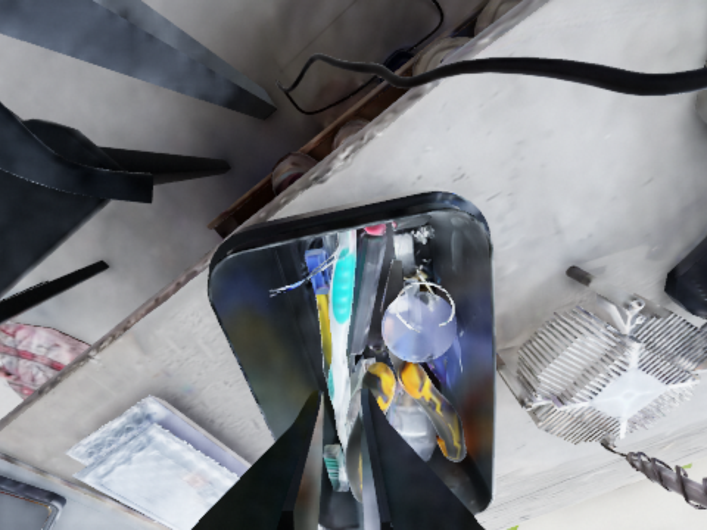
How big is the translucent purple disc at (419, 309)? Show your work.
Actual size ~ 4.4 cm
Edge pixels: (419, 281), (419, 361)
Apparent size = 361 - 281 = 80 px
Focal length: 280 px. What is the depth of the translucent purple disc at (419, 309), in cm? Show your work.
Depth = focal length * actual size / apparent size = 280 * 4.4 / 80 = 15.4 cm
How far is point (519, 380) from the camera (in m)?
0.168
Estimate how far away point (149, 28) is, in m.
0.214
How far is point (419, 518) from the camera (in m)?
0.066
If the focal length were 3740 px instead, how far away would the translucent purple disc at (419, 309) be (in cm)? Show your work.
Depth = focal length * actual size / apparent size = 3740 * 4.4 / 80 = 205.7 cm
